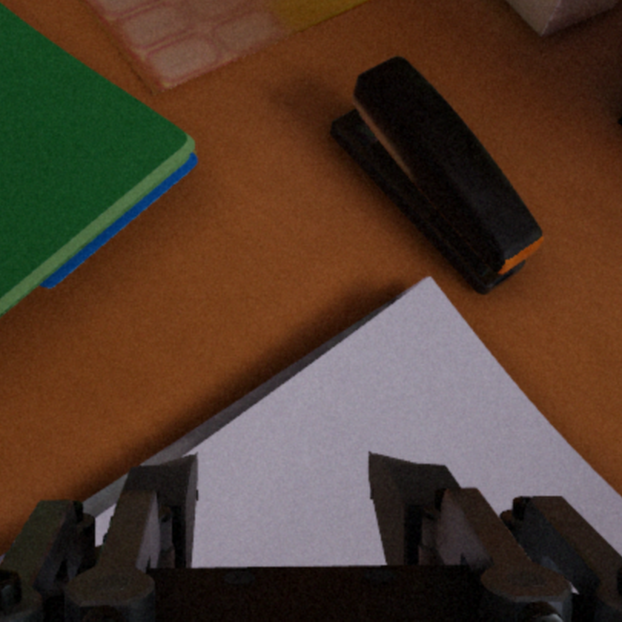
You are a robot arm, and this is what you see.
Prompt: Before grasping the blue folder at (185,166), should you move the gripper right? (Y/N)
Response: N

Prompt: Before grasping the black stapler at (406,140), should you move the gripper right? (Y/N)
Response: Y

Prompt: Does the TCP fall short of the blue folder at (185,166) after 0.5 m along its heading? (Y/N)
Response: N

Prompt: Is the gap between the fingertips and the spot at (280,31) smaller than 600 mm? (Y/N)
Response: Y

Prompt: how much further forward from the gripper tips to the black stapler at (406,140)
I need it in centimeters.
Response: 22 cm

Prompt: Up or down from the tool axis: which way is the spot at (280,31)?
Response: up

